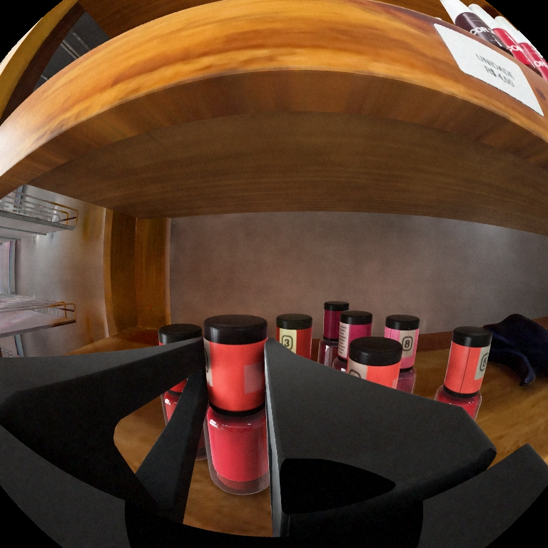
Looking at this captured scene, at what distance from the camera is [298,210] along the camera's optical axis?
0.356 meters

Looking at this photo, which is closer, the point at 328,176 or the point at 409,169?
the point at 409,169

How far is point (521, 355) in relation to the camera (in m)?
0.132

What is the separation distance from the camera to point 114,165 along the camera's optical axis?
15.9 cm

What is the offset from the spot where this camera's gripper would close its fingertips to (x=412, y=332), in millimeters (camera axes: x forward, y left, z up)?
(31, -93, -3)

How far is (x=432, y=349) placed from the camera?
0.252 m

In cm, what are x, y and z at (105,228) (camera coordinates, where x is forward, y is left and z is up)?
(30.0, 26.0, 7.0)

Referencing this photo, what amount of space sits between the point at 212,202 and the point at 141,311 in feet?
0.778

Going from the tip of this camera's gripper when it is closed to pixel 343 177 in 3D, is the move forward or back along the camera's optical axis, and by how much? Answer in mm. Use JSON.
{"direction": "forward", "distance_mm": 127}

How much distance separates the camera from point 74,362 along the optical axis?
0.028 metres

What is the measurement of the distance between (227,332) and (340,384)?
45 mm

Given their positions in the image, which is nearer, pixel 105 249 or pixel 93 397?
pixel 93 397

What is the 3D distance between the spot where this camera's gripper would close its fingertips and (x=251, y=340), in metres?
0.021

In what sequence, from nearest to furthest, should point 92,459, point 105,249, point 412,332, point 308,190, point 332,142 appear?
point 92,459, point 412,332, point 332,142, point 308,190, point 105,249

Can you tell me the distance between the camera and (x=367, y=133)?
129 mm

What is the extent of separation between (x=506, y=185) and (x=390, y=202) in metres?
0.160

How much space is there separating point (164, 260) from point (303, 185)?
26.5cm

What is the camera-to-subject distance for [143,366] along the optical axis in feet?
0.129

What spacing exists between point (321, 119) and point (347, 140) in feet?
0.107

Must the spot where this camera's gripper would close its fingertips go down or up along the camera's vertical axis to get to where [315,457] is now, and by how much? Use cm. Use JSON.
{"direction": "up", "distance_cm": 1.8}

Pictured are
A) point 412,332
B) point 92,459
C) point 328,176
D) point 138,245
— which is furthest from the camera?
point 138,245

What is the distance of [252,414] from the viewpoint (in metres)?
0.071

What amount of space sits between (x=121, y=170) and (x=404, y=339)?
0.836 ft

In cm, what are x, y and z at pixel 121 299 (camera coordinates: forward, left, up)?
(32.9, 24.6, -4.1)

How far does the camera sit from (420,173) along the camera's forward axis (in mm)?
181

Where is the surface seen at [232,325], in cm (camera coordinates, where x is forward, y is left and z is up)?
(7.1, 1.3, -1.6)

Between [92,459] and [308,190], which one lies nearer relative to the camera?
[92,459]
